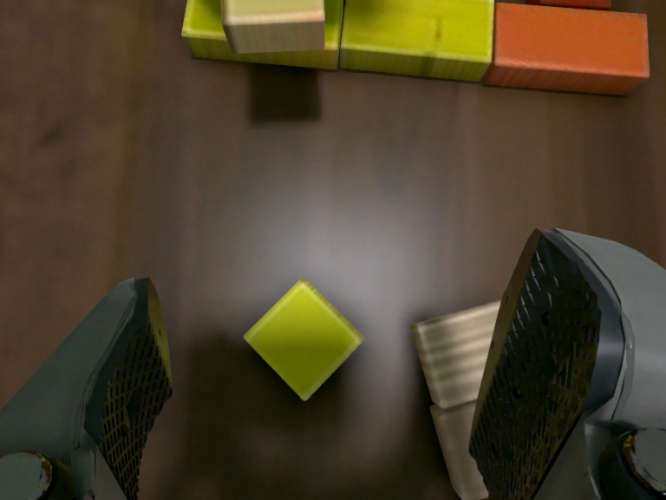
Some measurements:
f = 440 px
Which is farther from the spot the photo was taken from, the small yellow block at pixel (313, 335) or point (94, 345)?
the small yellow block at pixel (313, 335)
Straight-line distance, the small yellow block at pixel (313, 335) to the orange block at pixel (547, 48)? Give it in meters.
0.142 meters
Camera-to-orange block at pixel (547, 48) range? Give it in meters.
0.173 meters
camera-to-point (394, 410) minus camera-to-point (146, 396)? Give it in meters.
0.083 meters
